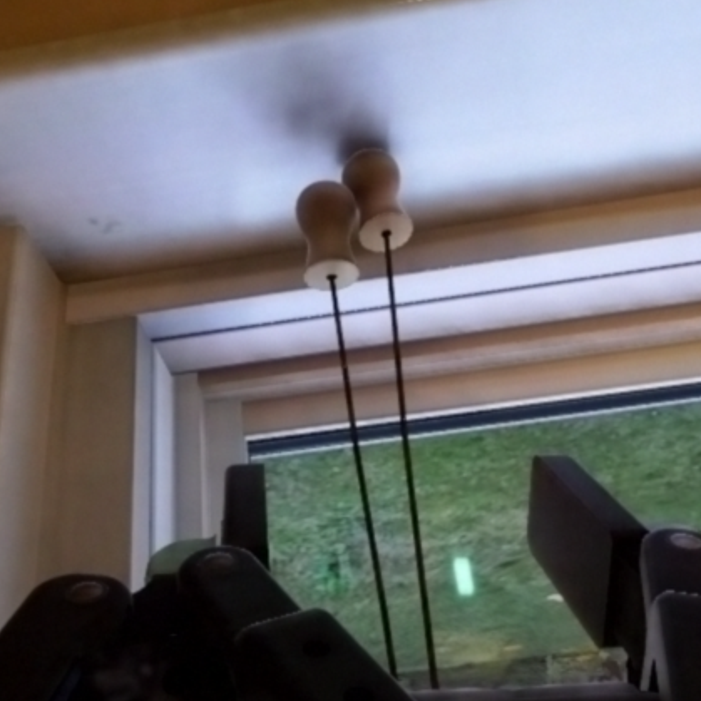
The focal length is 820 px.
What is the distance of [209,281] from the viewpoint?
29.2 cm

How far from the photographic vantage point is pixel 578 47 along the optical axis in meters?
0.237

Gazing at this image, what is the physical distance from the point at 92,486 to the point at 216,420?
3.12 inches

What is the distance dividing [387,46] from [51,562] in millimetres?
179

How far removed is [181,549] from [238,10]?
15.3 cm

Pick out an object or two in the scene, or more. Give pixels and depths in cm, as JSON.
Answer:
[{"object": "blind pull cords", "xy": [313, 209], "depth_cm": 24.1}]

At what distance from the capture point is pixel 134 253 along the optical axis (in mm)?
286

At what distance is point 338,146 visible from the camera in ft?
0.841

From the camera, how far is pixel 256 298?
0.288m

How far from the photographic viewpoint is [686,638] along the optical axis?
0.094 m

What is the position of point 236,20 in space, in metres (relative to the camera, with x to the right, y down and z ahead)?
(-0.031, -0.087, 0.219)

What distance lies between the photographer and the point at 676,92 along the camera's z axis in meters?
0.256

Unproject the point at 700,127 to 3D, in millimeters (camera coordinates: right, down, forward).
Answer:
(108, -69, 270)

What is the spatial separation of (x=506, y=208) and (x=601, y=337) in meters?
0.068

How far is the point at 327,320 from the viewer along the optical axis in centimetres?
30.5
